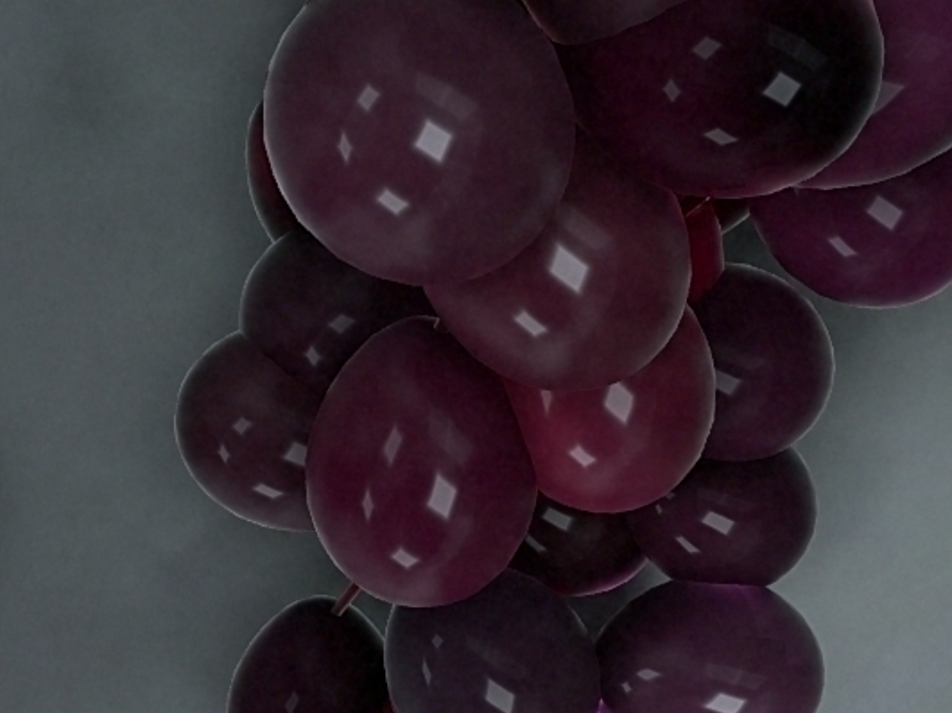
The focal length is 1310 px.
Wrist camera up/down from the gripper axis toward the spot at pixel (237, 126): up
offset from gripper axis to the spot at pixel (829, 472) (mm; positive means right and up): (38, -22)
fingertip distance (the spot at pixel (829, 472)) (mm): 58
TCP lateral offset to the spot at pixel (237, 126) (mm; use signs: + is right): -24
